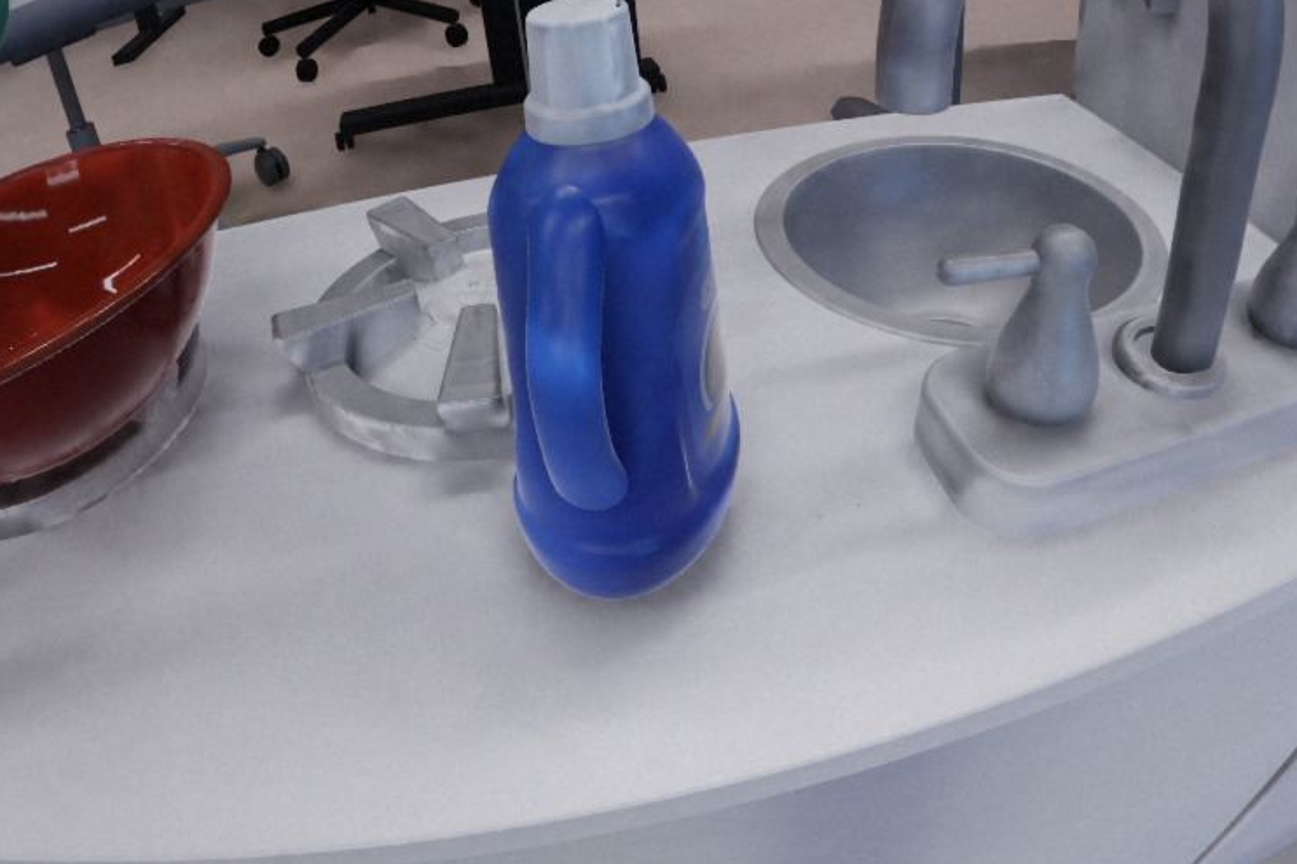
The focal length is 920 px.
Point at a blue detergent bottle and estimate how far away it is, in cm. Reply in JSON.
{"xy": [596, 273], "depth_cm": 16.3}
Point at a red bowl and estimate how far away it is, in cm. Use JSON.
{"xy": [93, 238], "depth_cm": 29.6}
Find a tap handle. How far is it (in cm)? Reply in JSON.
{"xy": [1055, 390], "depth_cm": 20.4}
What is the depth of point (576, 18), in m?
0.159
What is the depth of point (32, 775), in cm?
17.1
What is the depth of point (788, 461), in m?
0.241
